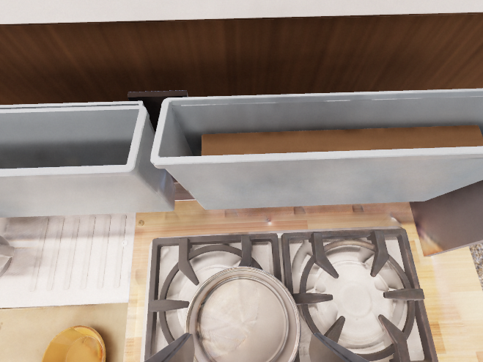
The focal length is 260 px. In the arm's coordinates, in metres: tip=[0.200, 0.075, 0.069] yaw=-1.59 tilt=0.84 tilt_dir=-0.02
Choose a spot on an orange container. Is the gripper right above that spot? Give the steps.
Orange container: pixel (72, 351)
Going straight down, the gripper lands at: (245, 315)
Error right in the picture ≈ -0.226 m
Error up in the picture ≈ -0.051 m
Picture right, in the arm's axes = (cos(yaw), sin(yaw)) = (cos(-1.59), sin(-1.59)) = (-0.019, -1.000)
Picture up, in the arm's axes = (-sin(yaw), cos(yaw)) = (1.000, -0.019)
Move = error right × picture right + error up × picture up = -0.226 × (-0.019, -1.000) + (-0.051) × (1.000, -0.019) = (-0.047, 0.227) m
New position = tip + move = (0.200, 0.075) + (-0.047, 0.227) = (0.153, 0.302) m
Length of the move = √((-0.047)² + 0.227²) = 0.232 m
Lined up (within 0.02 m)? 0.232 ≥ 0.02, so no
